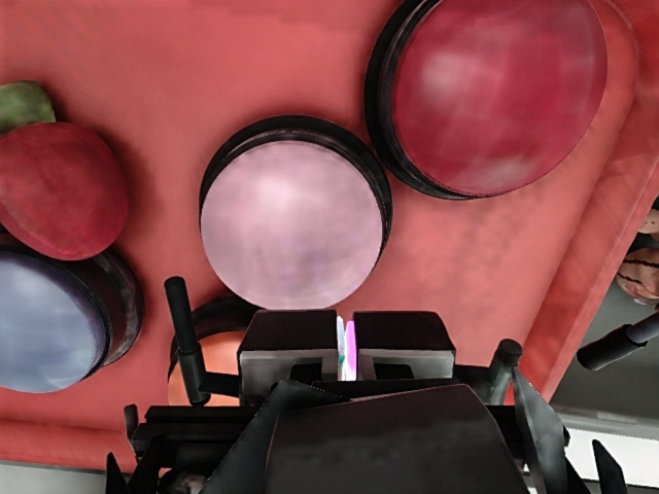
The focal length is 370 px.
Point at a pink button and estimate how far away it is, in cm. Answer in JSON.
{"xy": [262, 217], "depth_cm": 13.6}
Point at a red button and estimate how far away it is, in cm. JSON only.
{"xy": [503, 80], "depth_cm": 11.8}
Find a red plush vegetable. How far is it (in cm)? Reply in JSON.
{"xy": [56, 185], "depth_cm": 13.0}
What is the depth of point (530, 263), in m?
0.19
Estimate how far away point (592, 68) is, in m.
0.12
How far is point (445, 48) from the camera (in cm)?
11.8
